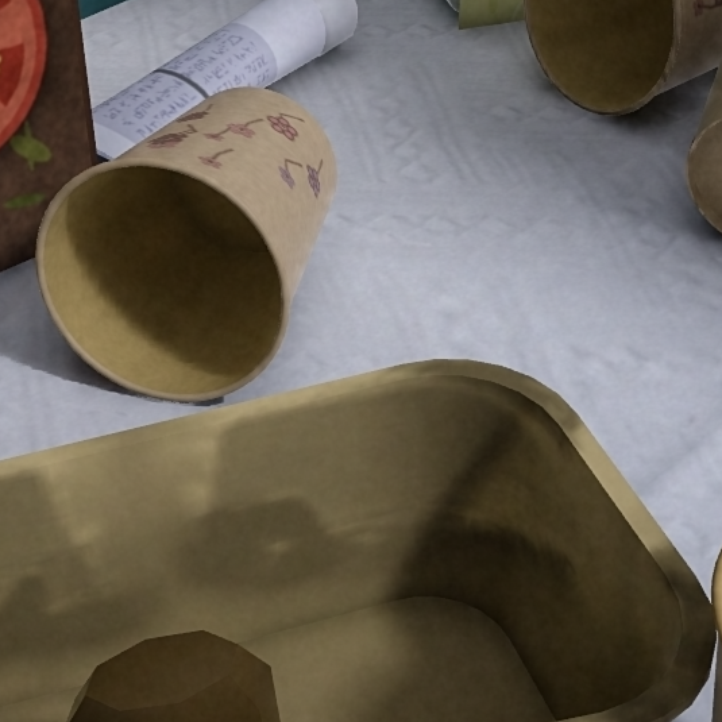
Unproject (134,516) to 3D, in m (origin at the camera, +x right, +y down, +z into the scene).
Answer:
(-0.048, 0.033, 0.357)

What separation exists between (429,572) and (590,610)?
5.5 centimetres

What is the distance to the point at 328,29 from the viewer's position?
607 millimetres

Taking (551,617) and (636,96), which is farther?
(636,96)

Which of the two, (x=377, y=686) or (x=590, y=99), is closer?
(x=377, y=686)

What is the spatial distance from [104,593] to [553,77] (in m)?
0.303

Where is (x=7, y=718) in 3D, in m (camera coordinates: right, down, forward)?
(-0.076, 0.077, 0.362)

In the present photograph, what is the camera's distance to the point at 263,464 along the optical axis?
0.363 m

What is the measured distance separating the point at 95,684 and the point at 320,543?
0.088 meters

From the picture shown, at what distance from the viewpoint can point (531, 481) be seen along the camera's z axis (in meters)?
0.365

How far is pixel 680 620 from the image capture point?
30.5 centimetres

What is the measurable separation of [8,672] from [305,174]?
173 millimetres

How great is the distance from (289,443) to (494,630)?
2.56 inches

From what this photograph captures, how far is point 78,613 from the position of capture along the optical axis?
36.2cm

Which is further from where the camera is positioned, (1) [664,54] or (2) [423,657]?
(1) [664,54]

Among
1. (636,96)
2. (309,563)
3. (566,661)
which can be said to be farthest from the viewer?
(636,96)

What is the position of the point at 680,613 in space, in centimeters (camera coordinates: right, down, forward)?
(5.8, 4.6, 30.6)

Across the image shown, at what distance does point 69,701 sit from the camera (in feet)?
1.199

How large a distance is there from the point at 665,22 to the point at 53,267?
279 mm

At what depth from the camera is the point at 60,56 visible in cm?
49.0

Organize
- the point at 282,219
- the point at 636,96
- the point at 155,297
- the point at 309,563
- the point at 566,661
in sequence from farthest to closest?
the point at 636,96, the point at 155,297, the point at 282,219, the point at 309,563, the point at 566,661

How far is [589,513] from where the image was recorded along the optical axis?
34.2cm

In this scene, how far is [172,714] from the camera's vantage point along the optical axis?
29.6 centimetres
